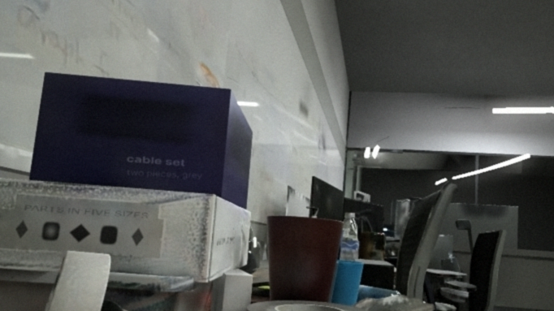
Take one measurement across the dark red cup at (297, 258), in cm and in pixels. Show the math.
Real span ≈ 7.7 cm
Opposite edges: (268, 258), (336, 260)
Span in pixels = √((336 - 268)² + (260 - 258)²) = 68 px
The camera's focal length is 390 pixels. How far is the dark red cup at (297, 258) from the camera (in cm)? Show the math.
Distance from the camera = focal length × real span / span in pixels = 390 × 7.7 / 68 = 44.2 cm
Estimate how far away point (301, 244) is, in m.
0.413
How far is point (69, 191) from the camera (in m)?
0.326
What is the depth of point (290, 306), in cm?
37.1
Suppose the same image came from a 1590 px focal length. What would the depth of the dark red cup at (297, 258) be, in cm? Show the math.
Distance from the camera = focal length × real span / span in pixels = 1590 × 7.7 / 68 = 180.0 cm
